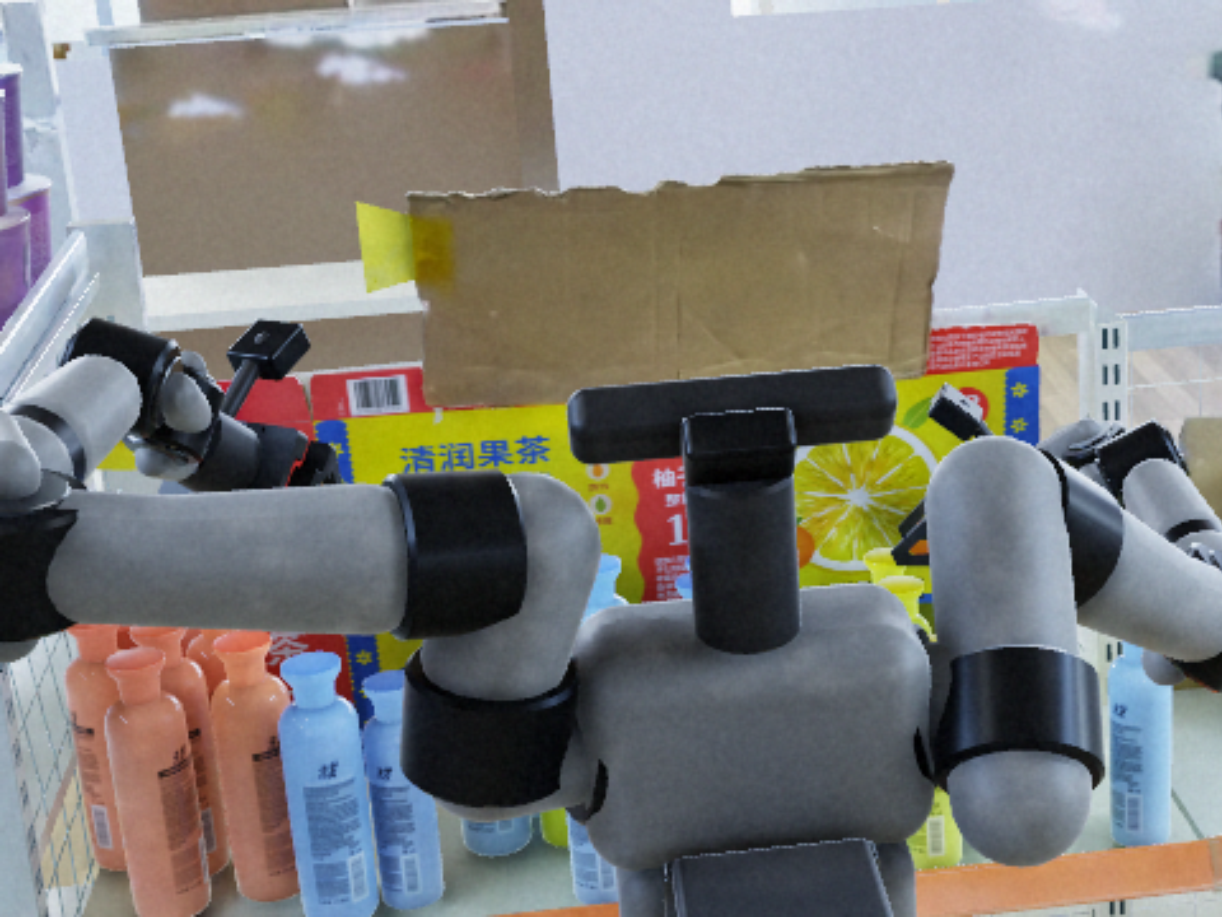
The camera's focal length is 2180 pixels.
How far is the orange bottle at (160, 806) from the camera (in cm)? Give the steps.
Real size ≈ 6.1 cm
Edge pixels: (117, 813), (198, 800)
Apparent size = √((198 - 117)² + (813 - 800)²) = 82 px
Depth = focal length × real size / apparent size = 2180 × 6.1 / 82 = 162.2 cm
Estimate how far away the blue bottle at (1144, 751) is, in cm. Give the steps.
Real size ≈ 4.9 cm
Edge pixels: (1108, 751), (1170, 751)
Apparent size = 1170 - 1108 = 62 px
Depth = focal length × real size / apparent size = 2180 × 4.9 / 62 = 172.3 cm
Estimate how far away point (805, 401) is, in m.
1.18
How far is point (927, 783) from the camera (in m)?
1.23
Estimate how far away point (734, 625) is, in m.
1.19
